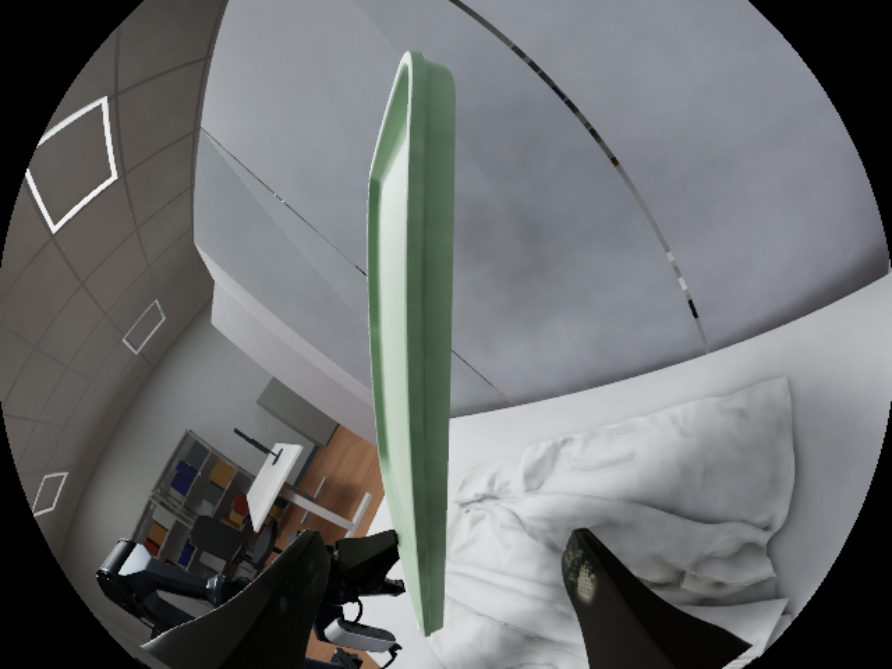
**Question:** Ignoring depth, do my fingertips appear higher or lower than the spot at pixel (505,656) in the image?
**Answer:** The fingertips are higher in the image.

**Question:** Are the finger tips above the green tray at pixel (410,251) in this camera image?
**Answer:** No.

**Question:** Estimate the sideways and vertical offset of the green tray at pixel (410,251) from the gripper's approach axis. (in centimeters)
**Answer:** The in-plane displacement from the gripper axis to the green tray at pixel (410,251) amounts to 1.0 cm to the left and 9.5 cm up.

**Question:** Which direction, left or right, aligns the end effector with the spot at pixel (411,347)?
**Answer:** Left.

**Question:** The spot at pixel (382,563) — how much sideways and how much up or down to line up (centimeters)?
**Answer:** You'd go 6.8 cm to the left and 21.1 cm down.

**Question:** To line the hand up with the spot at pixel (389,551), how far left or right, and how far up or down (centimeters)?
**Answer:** Approximately 5.8 cm to the left and 18.9 cm down.

